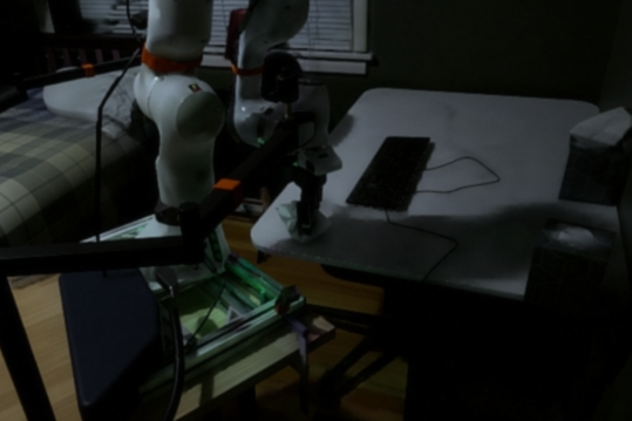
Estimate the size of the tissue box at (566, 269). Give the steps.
True size ≈ 17.0 cm
Opposite edges: (554, 310), (580, 224)
Size in pixels = √((580 - 554)² + (310 - 224)²) = 90 px
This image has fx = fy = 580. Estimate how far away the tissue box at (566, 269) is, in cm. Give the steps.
Depth = focal length · true size / size in pixels = 580 · 17.0 / 90 = 109.6 cm
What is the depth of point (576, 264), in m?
1.02
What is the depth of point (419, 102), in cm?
211.0
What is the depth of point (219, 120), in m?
0.99
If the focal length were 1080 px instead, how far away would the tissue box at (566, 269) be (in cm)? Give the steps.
Depth = focal length · true size / size in pixels = 1080 · 17.0 / 90 = 204.0 cm
